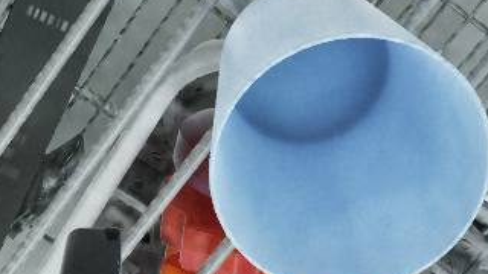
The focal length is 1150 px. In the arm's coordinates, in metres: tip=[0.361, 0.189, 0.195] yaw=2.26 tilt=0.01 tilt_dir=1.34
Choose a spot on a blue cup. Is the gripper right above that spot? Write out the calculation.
Blue cup: pixel (307, 183)
Going straight down, the gripper lands at: (295, 74)
Error right in the picture ≈ 0.002 m
Error up in the picture ≈ -0.018 m
Picture right, in the arm's axes = (cos(yaw), sin(yaw)) = (cos(2.26), sin(2.26)) = (-0.636, 0.772)
Picture up, in the arm's axes = (-sin(yaw), cos(yaw)) = (-0.772, -0.636)
Move = error right · picture right + error up · picture up = 0.002 · (-0.636, 0.772) + (-0.018) · (-0.772, -0.636) = (0.013, 0.013) m
New position = tip + move = (0.361, 0.189) + (0.013, 0.013) = (0.374, 0.202) m
Distance to move = √(0.013² + 0.013²) = 0.018 m
Lined up (within 0.02 m)? 0.018 < 0.02, so yes
